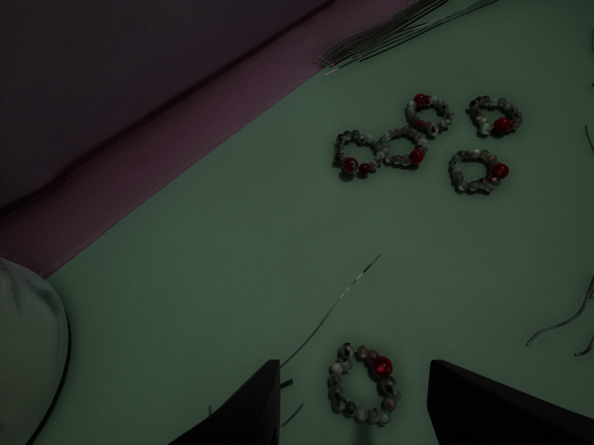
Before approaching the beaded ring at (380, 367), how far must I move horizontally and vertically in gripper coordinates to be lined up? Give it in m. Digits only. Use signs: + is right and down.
[0.016, 0.019]
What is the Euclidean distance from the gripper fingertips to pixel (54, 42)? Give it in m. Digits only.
0.172
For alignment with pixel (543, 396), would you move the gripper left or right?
right
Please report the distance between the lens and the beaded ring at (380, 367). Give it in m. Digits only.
0.116
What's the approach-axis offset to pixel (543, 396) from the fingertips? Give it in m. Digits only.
0.032
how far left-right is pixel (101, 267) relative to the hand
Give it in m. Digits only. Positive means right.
-0.105
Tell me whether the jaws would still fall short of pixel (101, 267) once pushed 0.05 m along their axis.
Yep.
